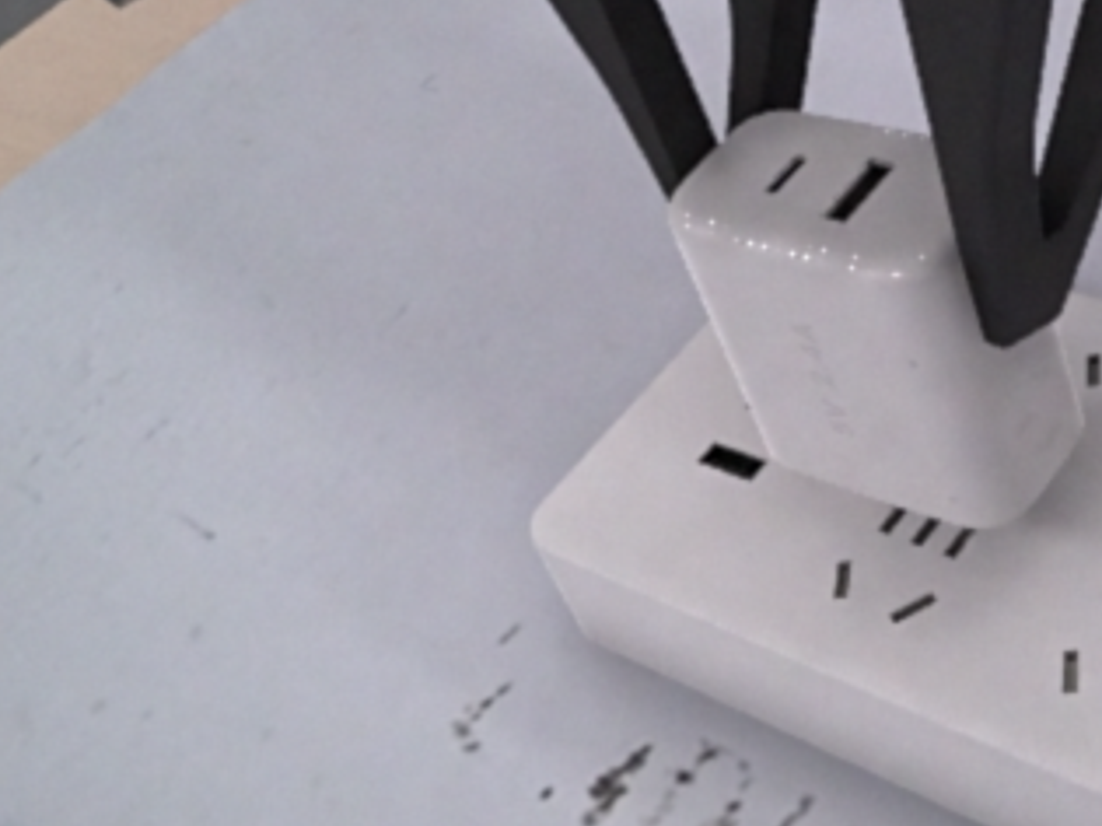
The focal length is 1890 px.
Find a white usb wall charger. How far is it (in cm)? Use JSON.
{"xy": [778, 274], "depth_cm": 25.4}
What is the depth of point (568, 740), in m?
0.323
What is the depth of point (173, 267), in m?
0.475
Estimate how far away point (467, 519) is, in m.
0.372
